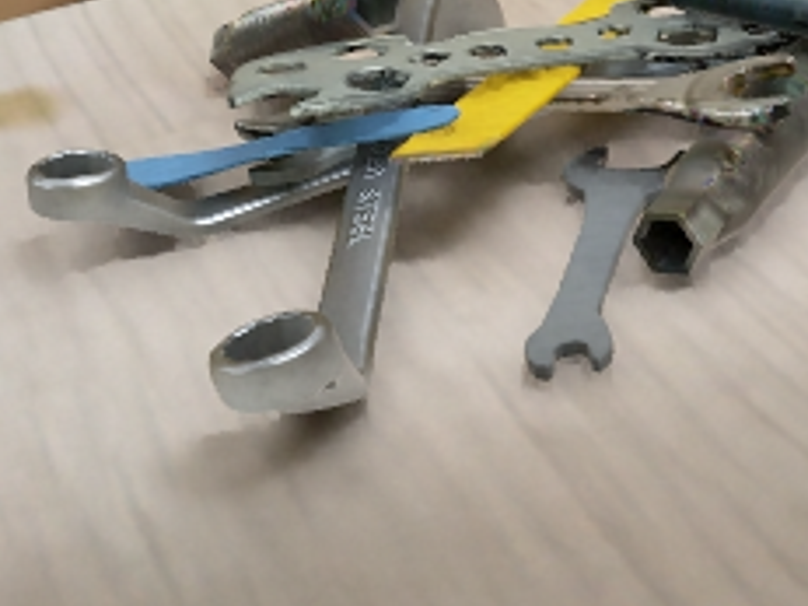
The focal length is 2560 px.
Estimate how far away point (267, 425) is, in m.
0.52
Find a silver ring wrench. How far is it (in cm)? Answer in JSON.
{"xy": [264, 355], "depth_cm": 50.4}
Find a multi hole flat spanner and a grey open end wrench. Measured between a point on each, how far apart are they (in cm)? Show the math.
Multi hole flat spanner: pixel (459, 61), depth ≈ 62.2 cm
Grey open end wrench: pixel (606, 225), depth ≈ 58.7 cm
Gap in the image plane ≈ 5.3 cm
Depth gap = 62.2 - 58.7 = 3.5 cm
Distance = √(gap in the image plane² + depth gap²) = √(5.3² + 3.5²) = 6.4 cm
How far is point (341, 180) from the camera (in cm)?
62.6
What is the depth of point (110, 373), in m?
0.55
